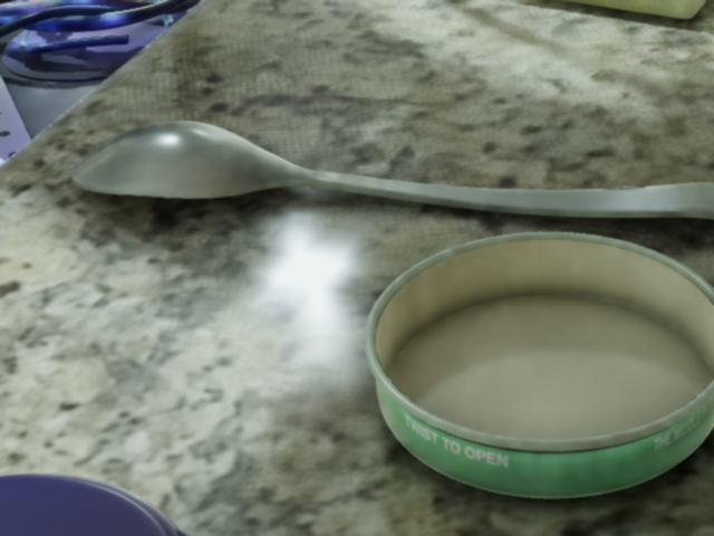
Operator: Find the depth of the surface at (548, 306). (Unit: centimetres) Use a full sentence.
Robot: Relative to the camera, the surface at (548, 306) sits at a depth of 39.2 cm.
Operator: Find the depth of the metal spoon located at (173, 162). (Unit: centimetres) Use a full sentence.
Robot: Relative to the camera, the metal spoon located at (173, 162) sits at a depth of 43.7 cm.
Operator: Find the depth of the green container located at (485, 333). (Unit: centimetres) Use a full sentence.
Robot: Relative to the camera, the green container located at (485, 333) sits at a depth of 38.5 cm.
Operator: Find the depth of the surface at (270, 156). (Unit: centimetres) Use a full sentence.
Robot: Relative to the camera, the surface at (270, 156) sits at a depth of 44.6 cm.
Operator: Find the depth of the surface at (180, 383). (Unit: centimetres) Use a full sentence.
Robot: Relative to the camera, the surface at (180, 383) sits at a depth of 38.0 cm.
Operator: Find the depth of the surface at (610, 115). (Unit: centimetres) Use a full sentence.
Robot: Relative to the camera, the surface at (610, 115) sits at a depth of 46.9 cm.
Operator: How far does the surface at (163, 314) lie from the point of view of this shot? (Unit: centimetres) Use a full sentence.
Robot: The surface at (163, 314) sits 40.3 cm from the camera.
